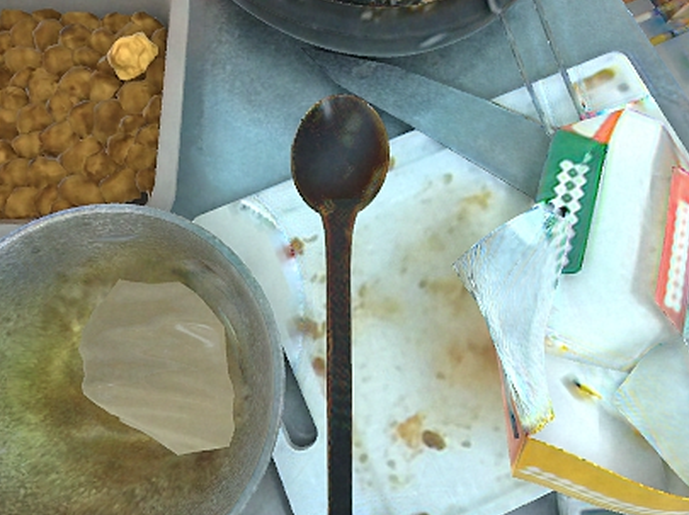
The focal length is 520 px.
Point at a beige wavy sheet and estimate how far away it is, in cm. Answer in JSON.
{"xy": [189, 403], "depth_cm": 28.1}
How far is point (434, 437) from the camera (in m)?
0.32
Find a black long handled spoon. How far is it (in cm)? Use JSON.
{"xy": [358, 158], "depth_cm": 21.0}
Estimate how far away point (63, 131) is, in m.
0.36
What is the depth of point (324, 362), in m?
0.33
